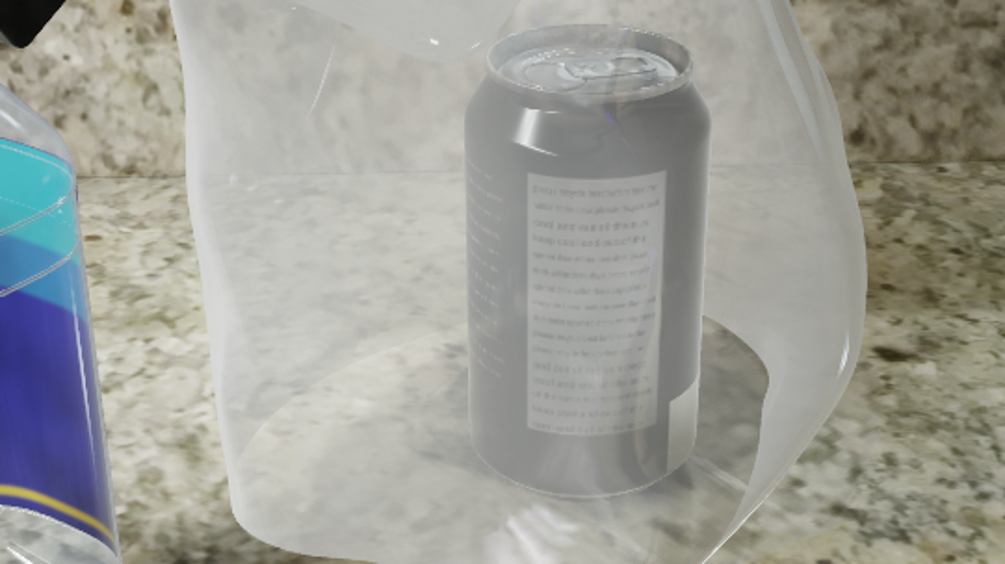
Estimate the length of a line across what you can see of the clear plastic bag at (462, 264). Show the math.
Actual size ~ 16.6 cm
Edges: (199, 264), (867, 264)
Size in pixels = 867 - 199 = 668 px
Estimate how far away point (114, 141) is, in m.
0.69
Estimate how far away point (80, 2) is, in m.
0.66
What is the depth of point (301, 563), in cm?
47.0
